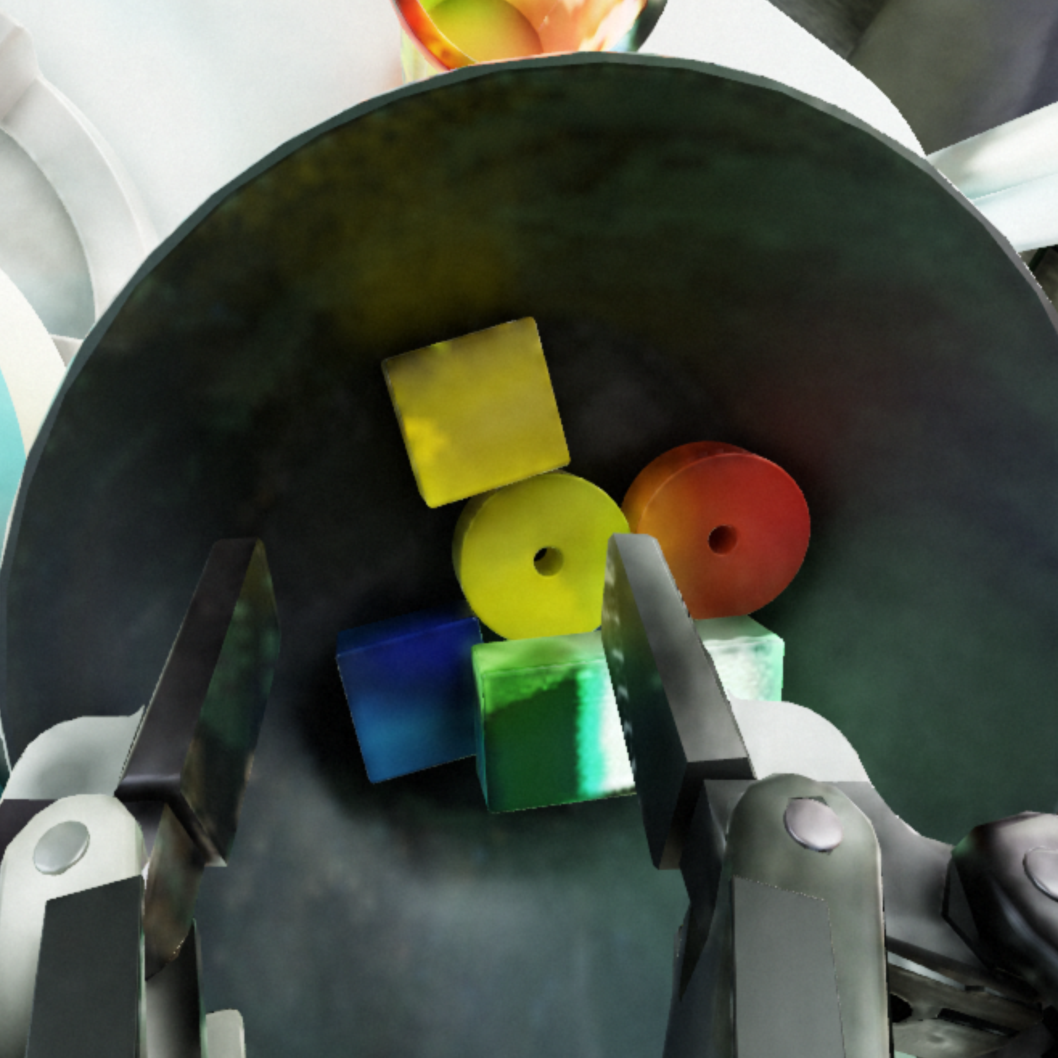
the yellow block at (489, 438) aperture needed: 1.2 inches.
